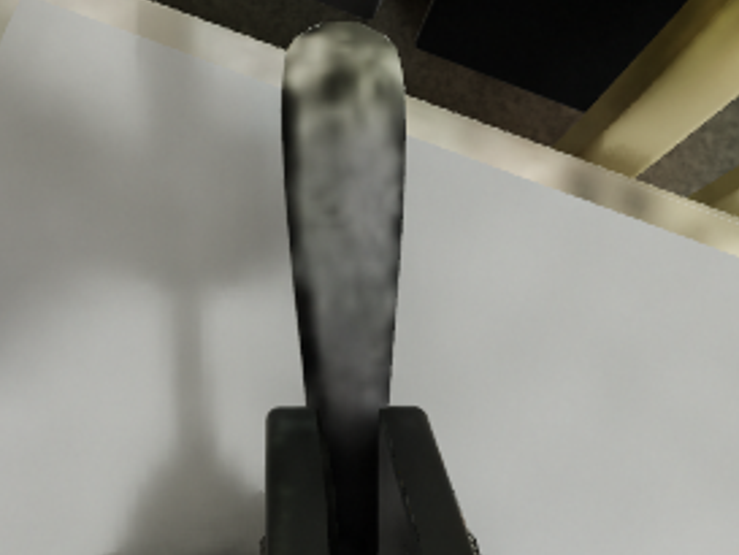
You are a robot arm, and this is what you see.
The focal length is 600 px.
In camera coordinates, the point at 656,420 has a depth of 15.1 cm.
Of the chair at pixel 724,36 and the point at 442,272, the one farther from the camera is the chair at pixel 724,36.
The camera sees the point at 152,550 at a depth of 12.9 cm.
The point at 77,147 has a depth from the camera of 13.7 cm.
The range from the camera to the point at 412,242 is 14.7 cm.
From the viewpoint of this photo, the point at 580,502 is 14.6 cm away.
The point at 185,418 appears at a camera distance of 13.4 cm.
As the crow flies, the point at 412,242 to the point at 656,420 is 6.9 cm.
